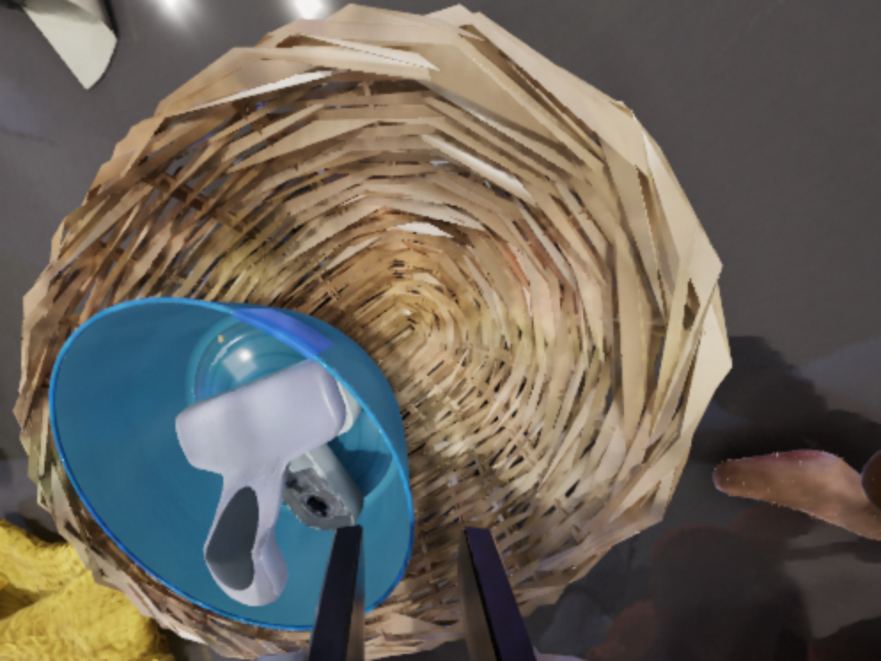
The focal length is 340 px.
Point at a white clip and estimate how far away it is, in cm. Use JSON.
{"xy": [280, 445], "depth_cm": 11.2}
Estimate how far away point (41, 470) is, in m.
0.13
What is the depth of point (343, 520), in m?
0.14
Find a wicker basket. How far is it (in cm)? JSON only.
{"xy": [449, 112], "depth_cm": 7.1}
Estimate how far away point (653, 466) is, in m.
0.07
